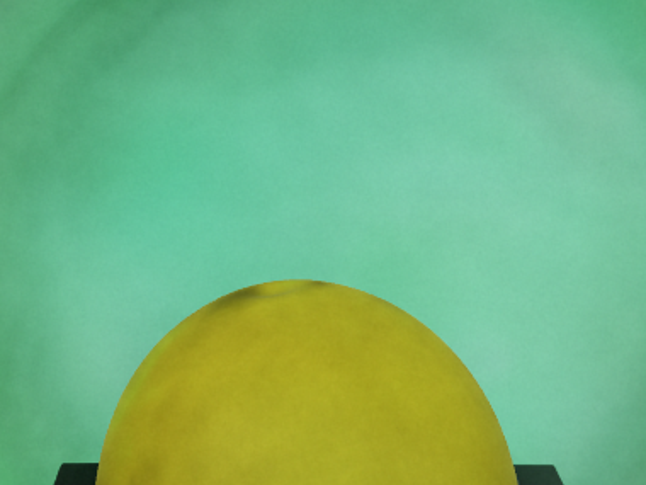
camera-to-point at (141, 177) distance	20.3 centimetres
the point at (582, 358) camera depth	21.6 centimetres
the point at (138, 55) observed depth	19.7 centimetres
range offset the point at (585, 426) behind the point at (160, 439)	8.7 centimetres
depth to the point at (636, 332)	21.5 centimetres
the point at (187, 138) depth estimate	20.1 centimetres
